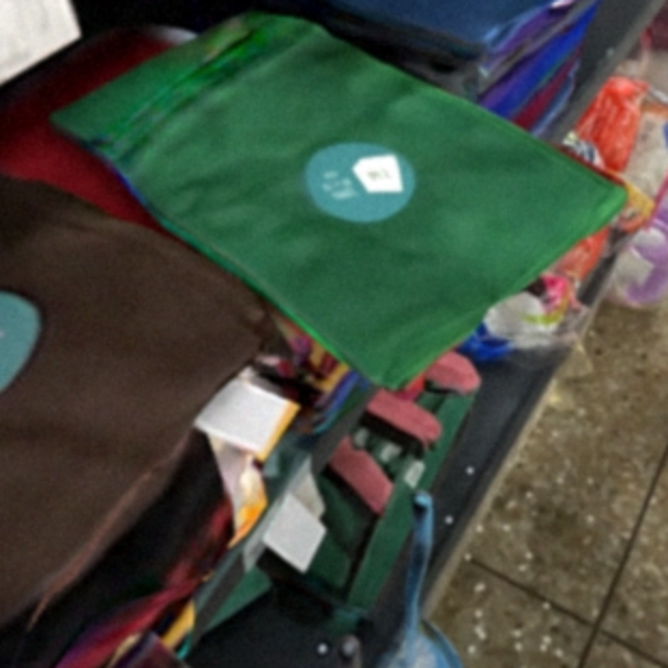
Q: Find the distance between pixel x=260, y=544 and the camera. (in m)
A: 0.513
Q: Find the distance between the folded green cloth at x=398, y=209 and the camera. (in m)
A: 0.468
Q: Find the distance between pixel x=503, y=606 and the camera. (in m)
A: 0.988
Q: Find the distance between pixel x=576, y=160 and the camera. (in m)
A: 0.505
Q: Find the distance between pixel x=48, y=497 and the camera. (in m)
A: 0.324
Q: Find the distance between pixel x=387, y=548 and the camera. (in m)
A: 0.858
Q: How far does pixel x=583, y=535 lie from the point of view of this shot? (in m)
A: 1.041
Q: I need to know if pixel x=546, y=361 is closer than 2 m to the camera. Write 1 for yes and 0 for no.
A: 1
